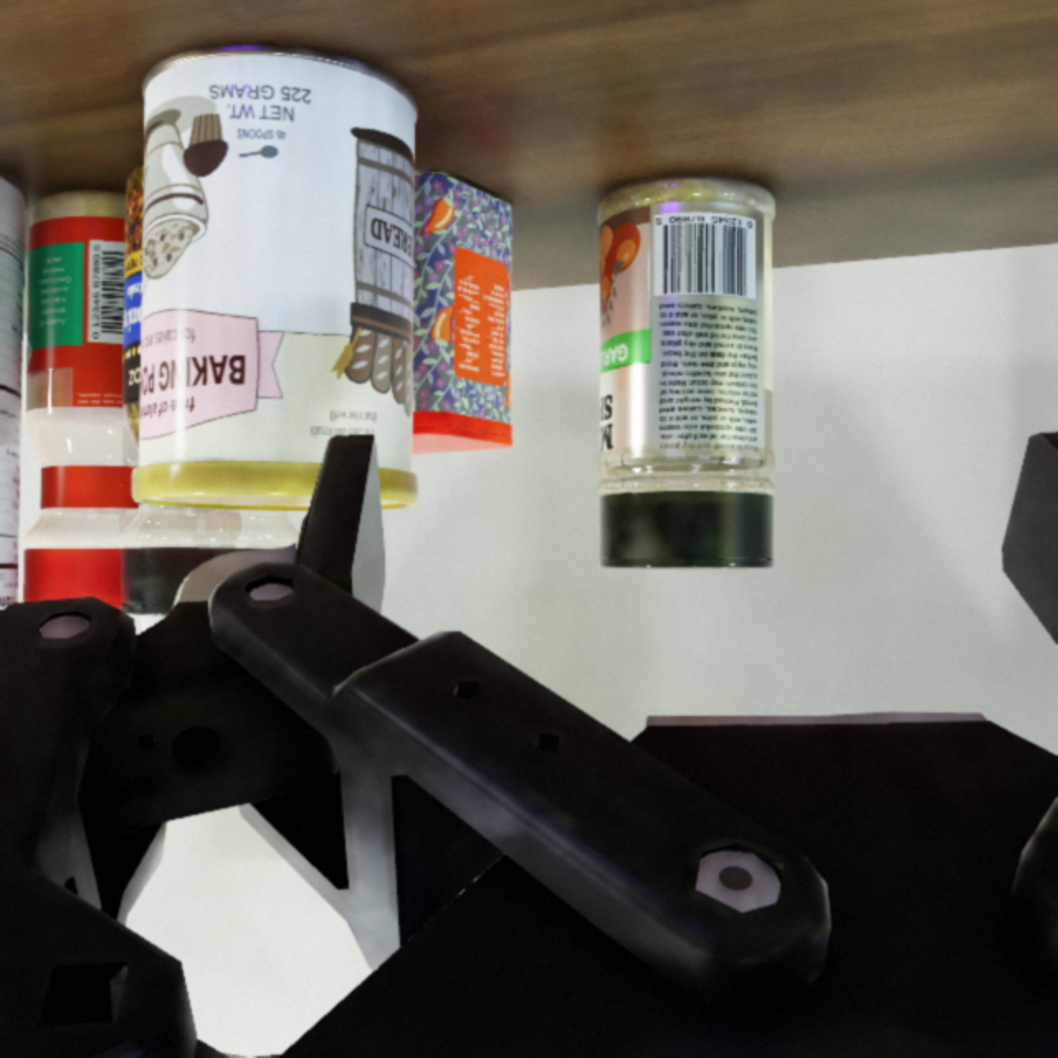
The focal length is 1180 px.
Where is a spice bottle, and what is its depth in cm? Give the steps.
Location: (686, 291)
Edges: (686, 175), (686, 490)
Apparent size = 490 - 175 = 315 px
Actual size: about 9.3 cm
Distance = focal length * actual size / apparent size = 1180 * 9.3 / 315 = 34.8 cm
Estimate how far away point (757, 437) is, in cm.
35.4
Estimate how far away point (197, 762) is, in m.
0.114
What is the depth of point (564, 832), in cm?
8.0
